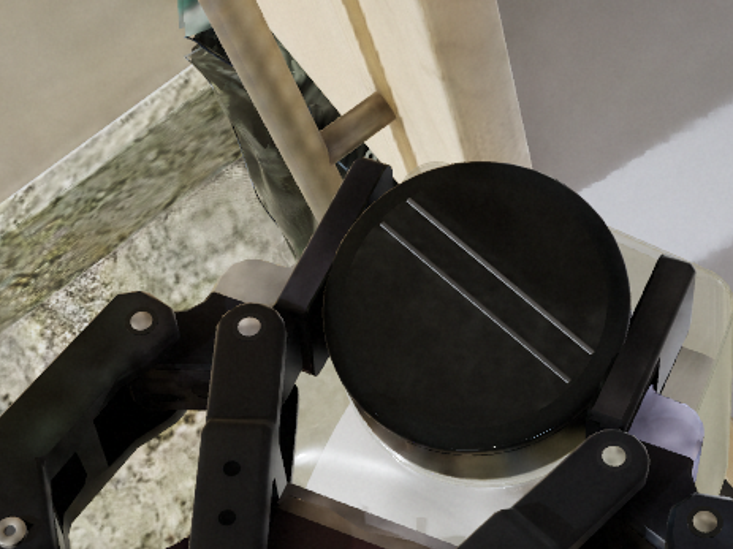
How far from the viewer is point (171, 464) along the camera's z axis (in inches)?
48.48

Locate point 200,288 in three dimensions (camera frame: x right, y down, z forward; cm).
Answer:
(-10.7, 0.9, 126.8)

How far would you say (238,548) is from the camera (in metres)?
0.32

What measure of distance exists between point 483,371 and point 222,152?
94.4 centimetres

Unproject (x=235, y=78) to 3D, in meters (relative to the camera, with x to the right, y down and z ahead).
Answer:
(-0.073, -0.109, 1.090)

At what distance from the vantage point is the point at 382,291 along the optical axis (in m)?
0.35

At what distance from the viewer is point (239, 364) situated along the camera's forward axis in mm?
339

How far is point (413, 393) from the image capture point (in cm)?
34.1

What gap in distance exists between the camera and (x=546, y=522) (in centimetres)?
31.9

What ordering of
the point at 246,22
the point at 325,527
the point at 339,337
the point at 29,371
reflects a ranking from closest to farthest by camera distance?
1. the point at 325,527
2. the point at 339,337
3. the point at 246,22
4. the point at 29,371

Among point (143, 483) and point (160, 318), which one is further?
point (143, 483)

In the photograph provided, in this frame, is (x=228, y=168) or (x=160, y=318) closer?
(x=160, y=318)

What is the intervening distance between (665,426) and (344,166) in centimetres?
76.0

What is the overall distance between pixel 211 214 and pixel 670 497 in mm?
974

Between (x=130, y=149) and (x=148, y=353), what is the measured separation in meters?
0.87

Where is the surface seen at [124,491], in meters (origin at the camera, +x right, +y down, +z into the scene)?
(-0.151, 0.135, 1.230)

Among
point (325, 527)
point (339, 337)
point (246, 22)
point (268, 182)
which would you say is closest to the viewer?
point (325, 527)

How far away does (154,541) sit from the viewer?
1216 mm

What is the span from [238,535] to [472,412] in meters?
0.05

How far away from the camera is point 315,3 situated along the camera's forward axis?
53.2 centimetres

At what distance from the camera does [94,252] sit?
127.0 centimetres

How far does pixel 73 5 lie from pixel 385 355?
0.77 metres

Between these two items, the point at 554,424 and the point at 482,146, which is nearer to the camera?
the point at 554,424
